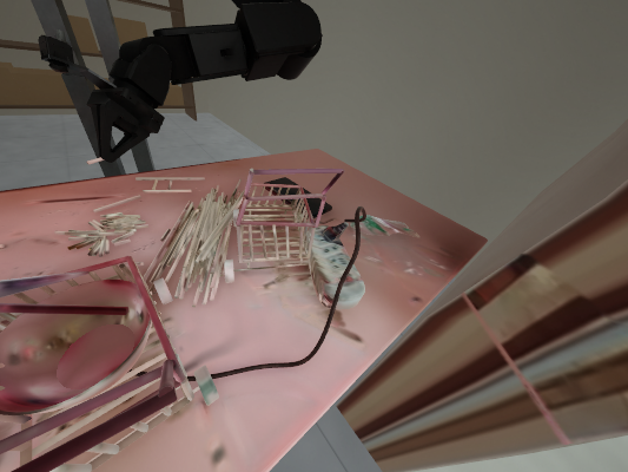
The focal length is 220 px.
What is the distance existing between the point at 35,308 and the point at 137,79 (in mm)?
342

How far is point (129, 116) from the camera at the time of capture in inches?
12.43

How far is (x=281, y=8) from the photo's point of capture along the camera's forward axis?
0.419m

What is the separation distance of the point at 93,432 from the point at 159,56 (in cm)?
47.4

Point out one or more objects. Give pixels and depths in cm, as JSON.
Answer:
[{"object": "dark cord", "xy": [364, 216], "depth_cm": 27.1}]

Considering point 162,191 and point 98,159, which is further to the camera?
point 162,191

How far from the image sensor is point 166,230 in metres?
0.331

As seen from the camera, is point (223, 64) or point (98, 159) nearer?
point (98, 159)

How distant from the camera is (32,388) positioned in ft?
0.437

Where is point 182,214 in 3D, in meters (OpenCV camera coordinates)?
(-0.239, -0.038, 0.368)

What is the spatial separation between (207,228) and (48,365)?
0.230 metres

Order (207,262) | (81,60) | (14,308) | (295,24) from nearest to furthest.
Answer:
(14,308) → (207,262) → (295,24) → (81,60)

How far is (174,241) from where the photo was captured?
0.319 meters

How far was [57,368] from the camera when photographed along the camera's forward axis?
0.151 metres

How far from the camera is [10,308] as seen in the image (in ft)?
0.428

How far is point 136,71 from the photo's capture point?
11.88 inches

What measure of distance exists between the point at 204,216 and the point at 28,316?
0.796 feet

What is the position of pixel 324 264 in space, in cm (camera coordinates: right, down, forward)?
(1.0, 3.7, 28.5)
